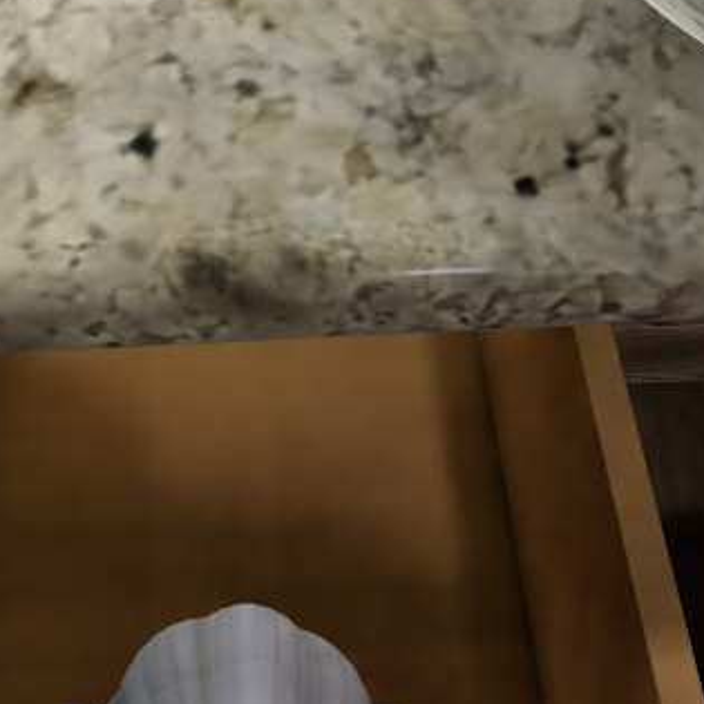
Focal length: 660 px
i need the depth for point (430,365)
13.0 inches
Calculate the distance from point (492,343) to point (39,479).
8.2 inches
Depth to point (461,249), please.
6.4 inches
